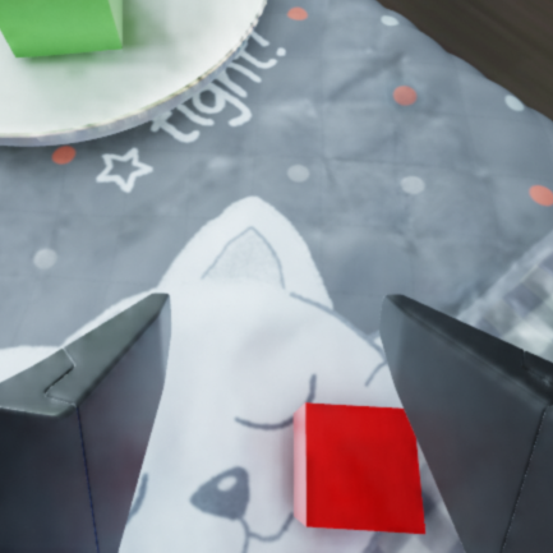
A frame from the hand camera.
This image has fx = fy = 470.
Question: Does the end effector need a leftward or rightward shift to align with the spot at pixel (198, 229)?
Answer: Left.

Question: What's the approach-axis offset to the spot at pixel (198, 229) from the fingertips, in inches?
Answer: Approx. 2.9 in.

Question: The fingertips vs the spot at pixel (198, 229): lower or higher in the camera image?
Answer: Lower.

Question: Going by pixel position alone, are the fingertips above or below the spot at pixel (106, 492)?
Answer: Above.

